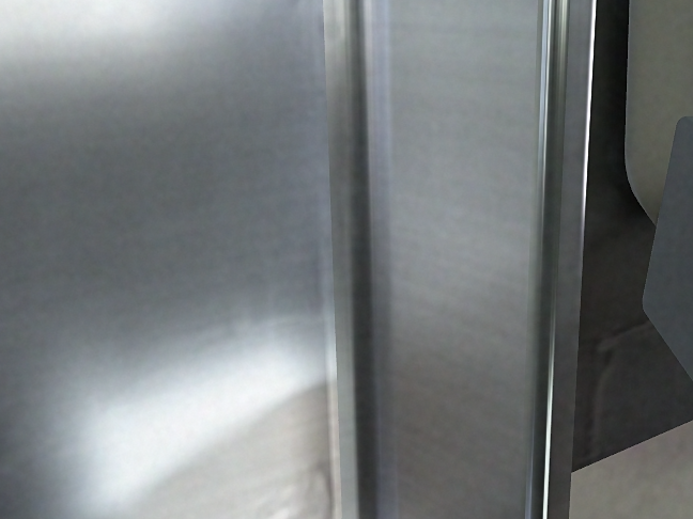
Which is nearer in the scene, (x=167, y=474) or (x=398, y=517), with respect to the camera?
(x=167, y=474)

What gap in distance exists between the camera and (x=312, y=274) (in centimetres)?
25.6

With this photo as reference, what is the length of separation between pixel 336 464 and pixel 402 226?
0.265ft

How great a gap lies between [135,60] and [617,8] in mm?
163

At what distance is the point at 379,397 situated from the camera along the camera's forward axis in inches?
10.91

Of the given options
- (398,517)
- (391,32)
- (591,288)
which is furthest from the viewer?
(591,288)

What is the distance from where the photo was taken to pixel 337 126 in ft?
0.81

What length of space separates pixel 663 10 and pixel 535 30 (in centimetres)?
8.1

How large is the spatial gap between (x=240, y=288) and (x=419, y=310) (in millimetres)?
52

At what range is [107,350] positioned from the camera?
22.6 centimetres

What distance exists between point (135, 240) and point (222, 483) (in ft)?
0.26

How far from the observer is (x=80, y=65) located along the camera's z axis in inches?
7.96

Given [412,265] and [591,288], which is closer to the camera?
[412,265]

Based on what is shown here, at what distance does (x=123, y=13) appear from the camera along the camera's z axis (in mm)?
204

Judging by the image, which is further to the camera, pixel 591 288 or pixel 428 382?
pixel 591 288

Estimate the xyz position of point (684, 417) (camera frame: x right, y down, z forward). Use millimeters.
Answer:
(136, 63, 366)

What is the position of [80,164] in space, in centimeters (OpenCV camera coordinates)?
(-6.3, -2.2, 20.9)

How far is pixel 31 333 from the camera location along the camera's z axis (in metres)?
0.21

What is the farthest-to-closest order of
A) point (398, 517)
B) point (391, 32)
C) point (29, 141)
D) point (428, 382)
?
point (398, 517) → point (428, 382) → point (391, 32) → point (29, 141)

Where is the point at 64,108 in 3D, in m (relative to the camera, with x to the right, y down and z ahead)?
(-0.065, -0.035, 0.203)

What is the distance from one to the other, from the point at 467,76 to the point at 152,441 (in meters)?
0.13

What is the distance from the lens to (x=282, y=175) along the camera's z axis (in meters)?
0.24

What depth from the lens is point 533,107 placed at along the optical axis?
21.0 cm
